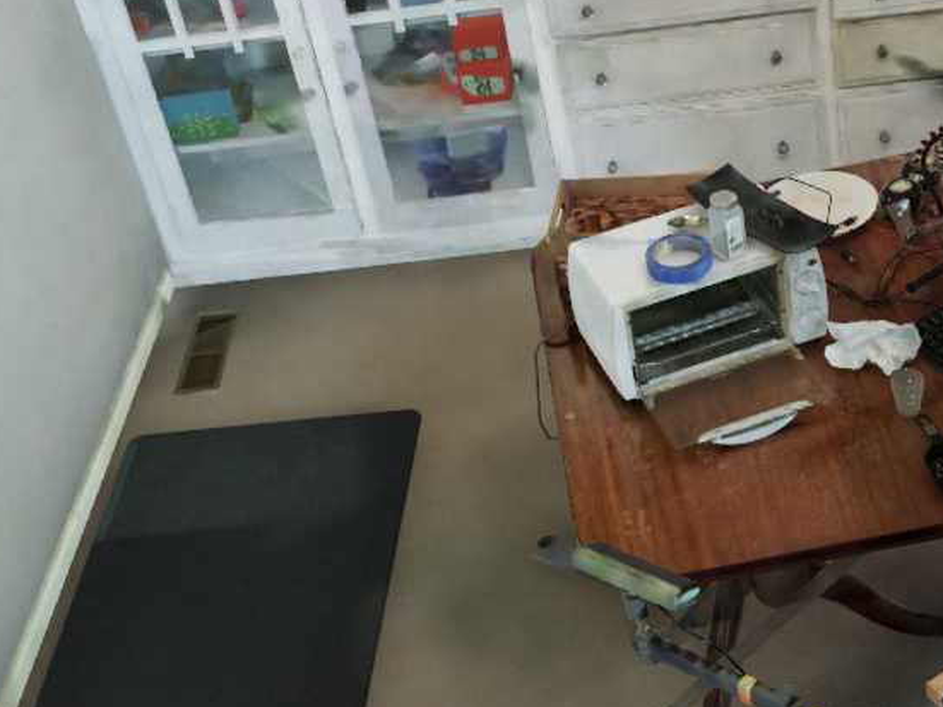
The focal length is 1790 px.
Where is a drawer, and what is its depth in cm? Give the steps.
Position in the image: (755, 59)
Opposite edges: (561, 78), (817, 46)
Span in the image = sqrt((817 - 561)**2 + (78 - 46)**2) = 258 px
Real span ~ 63.8 cm
Distance from the camera = focal length * real span / span in the image = 1790 * 63.8 / 258 = 442.6 cm
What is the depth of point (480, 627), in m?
3.69
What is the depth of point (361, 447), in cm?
419.5
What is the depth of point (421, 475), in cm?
409.9
